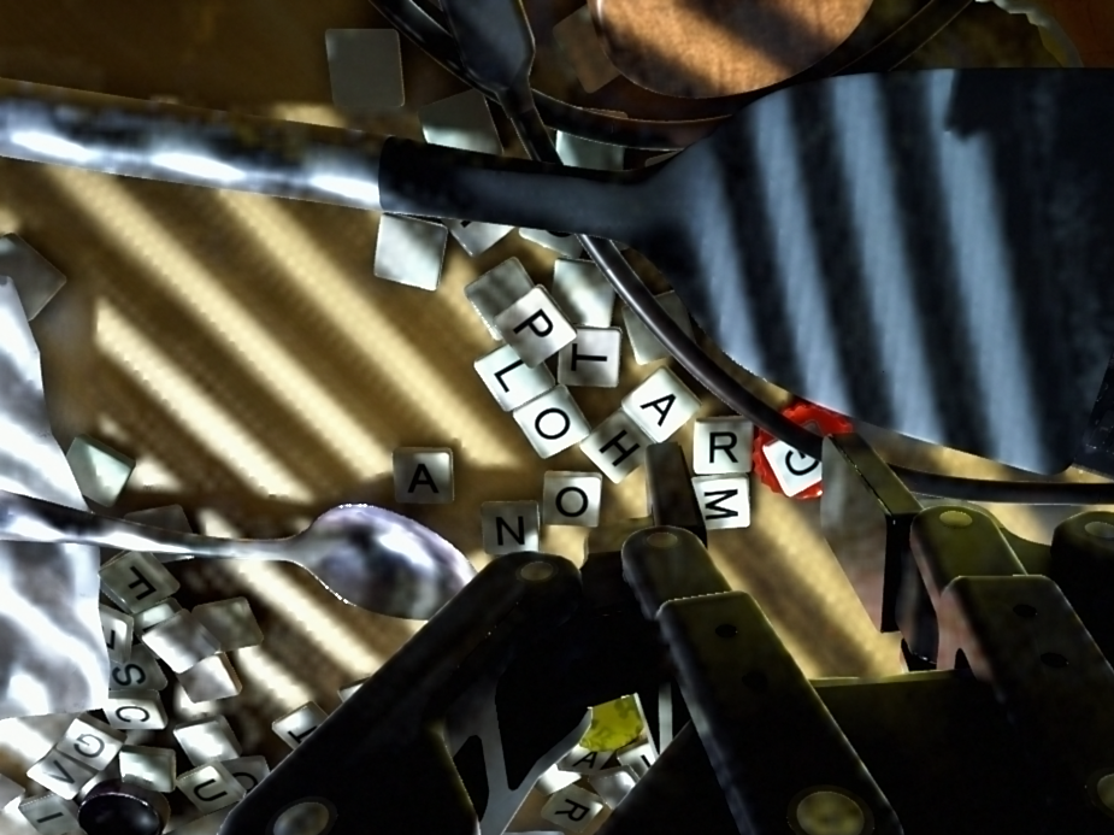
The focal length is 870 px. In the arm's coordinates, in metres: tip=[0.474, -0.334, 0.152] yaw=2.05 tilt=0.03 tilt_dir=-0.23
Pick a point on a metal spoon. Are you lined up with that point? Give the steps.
Metal spoon: pixel (387, 566)
Spot straight below the gripper: (692, 336)
Offset right in the picture ≈ -0.105 m
Offset up in the picture ≈ -0.074 m
Picture right, in the arm's axes = (cos(yaw), sin(yaw)) = (cos(2.05), sin(2.05)) = (-0.461, 0.887)
Picture up, in the arm's axes = (-sin(yaw), cos(yaw)) = (-0.887, -0.461)
Move = offset right · picture right + offset up · picture up = -0.105 · (-0.461, 0.887) + (-0.074) · (-0.887, -0.461) = (0.114, -0.059) m
Goal = tip + move = (0.474, -0.334) + (0.114, -0.059) = (0.588, -0.393) m
Length of the move = √(0.114² + (-0.059)²) = 0.128 m
Lined up (within 0.02 m)? 0.128 ≥ 0.02, so no
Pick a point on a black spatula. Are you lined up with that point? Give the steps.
Black spatula: pixel (878, 260)
Spot straight below the gripper: (692, 336)
Offset right in the picture ≈ 0.044 m
Offset up in the picture ≈ 0.027 m
Picture right, in the arm's axes = (cos(yaw), sin(yaw)) = (cos(2.05), sin(2.05)) = (-0.461, 0.887)
Picture up, in the arm's axes = (-sin(yaw), cos(yaw)) = (-0.887, -0.461)
Move = offset right · picture right + offset up · picture up = 0.044 · (-0.461, 0.887) + 0.027 · (-0.887, -0.461) = (-0.044, 0.027) m
Goal = tip + move = (0.474, -0.334) + (-0.044, 0.027) = (0.430, -0.307) m
Length of the move = √((-0.044)² + 0.027²) = 0.052 m
Lined up (within 0.02 m)? 0.052 ≥ 0.02, so no
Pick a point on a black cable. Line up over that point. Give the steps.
Black cable: pixel (481, 40)
Spot straight below the gripper: (692, 336)
Offset right in the picture ≈ -0.052 m
Offset up in the picture ≈ 0.084 m
Picture right, in the arm's axes = (cos(yaw), sin(yaw)) = (cos(2.05), sin(2.05)) = (-0.461, 0.887)
Picture up, in the arm's axes = (-sin(yaw), cos(yaw)) = (-0.887, -0.461)
Move = offset right · picture right + offset up · picture up = -0.052 · (-0.461, 0.887) + 0.084 · (-0.887, -0.461) = (-0.051, -0.085) m
Goal = tip + move = (0.474, -0.334) + (-0.051, -0.085) = (0.423, -0.419) m
Length of the move = √((-0.051)² + (-0.085)²) = 0.099 m
Lined up before moving (within 0.02 m)? 0.099 ≥ 0.02, so no
